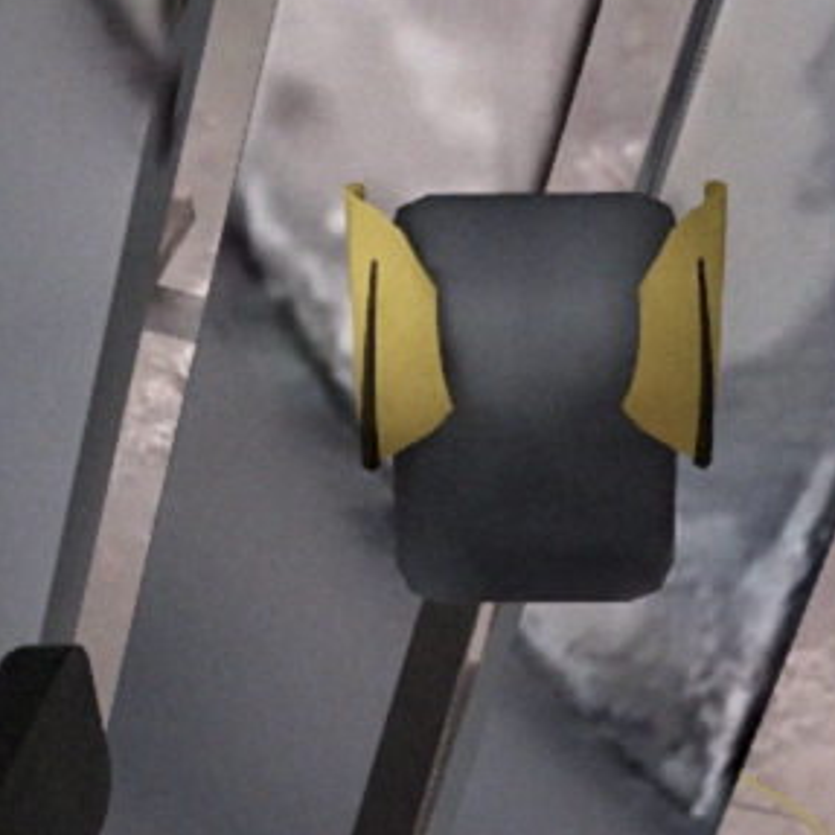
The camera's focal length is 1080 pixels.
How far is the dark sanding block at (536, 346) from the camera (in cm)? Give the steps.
True size ≈ 7.4 cm
Opposite edges: (535, 192), (538, 602)
Size in pixels = sqrt((538 - 535)^2 + (602 - 192)^2) = 410 px
Depth = focal length * true size / size in pixels = 1080 * 7.4 / 410 = 19.5 cm
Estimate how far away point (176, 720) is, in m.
0.215
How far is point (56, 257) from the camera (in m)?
0.192
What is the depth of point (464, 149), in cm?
18.8
